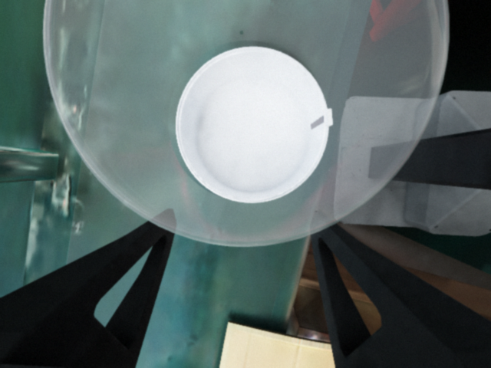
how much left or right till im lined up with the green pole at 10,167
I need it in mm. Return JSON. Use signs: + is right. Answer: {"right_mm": -299}
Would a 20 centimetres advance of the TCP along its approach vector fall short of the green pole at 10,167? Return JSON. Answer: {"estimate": false}
